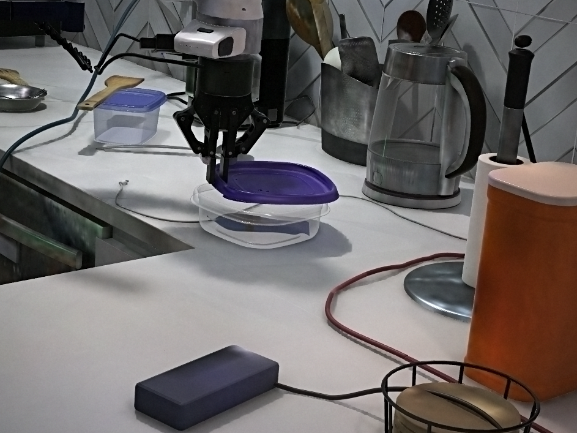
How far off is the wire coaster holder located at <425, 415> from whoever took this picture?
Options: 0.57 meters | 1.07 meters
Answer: 1.07 meters
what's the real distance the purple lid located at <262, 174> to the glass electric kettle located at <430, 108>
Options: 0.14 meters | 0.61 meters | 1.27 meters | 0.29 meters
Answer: 0.29 meters
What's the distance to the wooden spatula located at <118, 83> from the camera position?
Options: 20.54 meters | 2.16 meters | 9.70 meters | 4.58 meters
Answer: 2.16 meters
